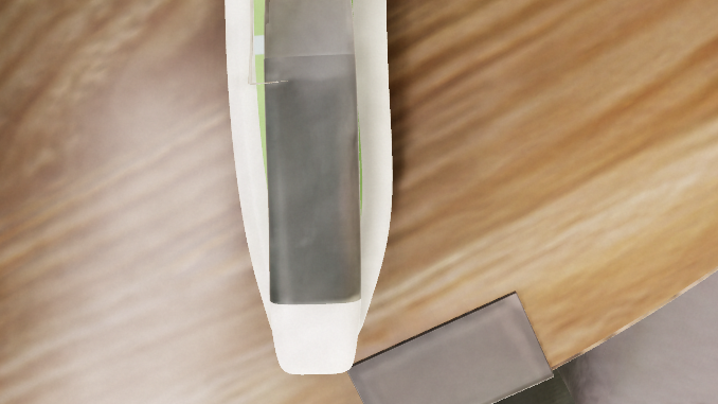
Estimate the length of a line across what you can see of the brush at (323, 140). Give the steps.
Physical size ≈ 3.7 cm
Edges: (233, 143), (391, 138)
Size in the image = √((391 − 233)² + (143 − 138)²) = 158 px
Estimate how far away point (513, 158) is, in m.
0.27
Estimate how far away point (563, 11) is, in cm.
26.1
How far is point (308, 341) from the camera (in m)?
0.22
